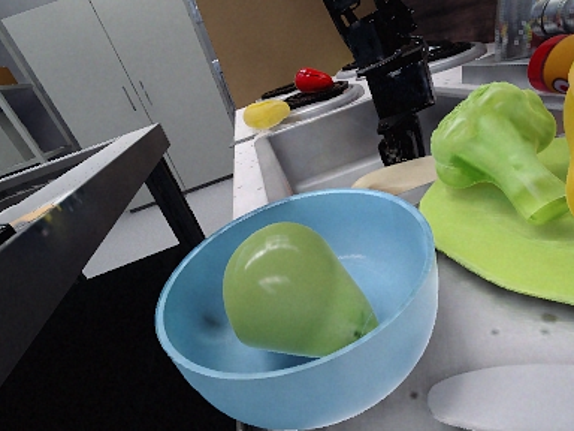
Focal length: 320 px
Of the green toy located at (281, 306) and the red chili pepper located at (323, 81), which is a longer way from the camera? The red chili pepper
How much extra distance from the camera does point (236, 189) have compared with point (446, 241) (centimetres)? 13.6 cm
Point (236, 189) is how far from the green broccoli located at (474, 129) (centimetres)? 16.8 cm
Tell me the distance from the viewpoint to point (540, 114). Give it in centimetres. 10.1 cm
For this image, determine the depth of the green broccoli located at (474, 129). Give it in centimetres. 10.1 cm
Ranking point (501, 406) and point (93, 198) by distance from the camera, which comes out farther? Point (93, 198)
When you look at this photo, can you tell me which of the two, point (136, 24) or point (452, 74), is positioned farther away from the camera that took it? Point (136, 24)
